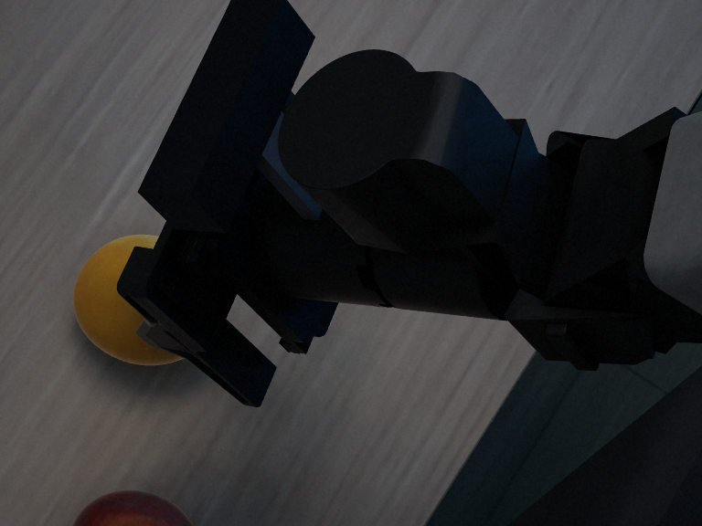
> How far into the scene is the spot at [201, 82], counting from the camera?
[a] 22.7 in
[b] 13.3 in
[a] 22.7 in
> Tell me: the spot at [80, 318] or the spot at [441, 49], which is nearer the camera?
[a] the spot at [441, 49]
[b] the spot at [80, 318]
[b] the spot at [80, 318]
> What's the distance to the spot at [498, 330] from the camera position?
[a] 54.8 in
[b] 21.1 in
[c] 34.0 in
[c] 34.0 in
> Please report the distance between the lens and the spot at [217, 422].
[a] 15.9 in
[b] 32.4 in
[b] 32.4 in
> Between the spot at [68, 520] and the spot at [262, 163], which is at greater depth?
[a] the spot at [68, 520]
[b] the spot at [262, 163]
[a] the spot at [68, 520]
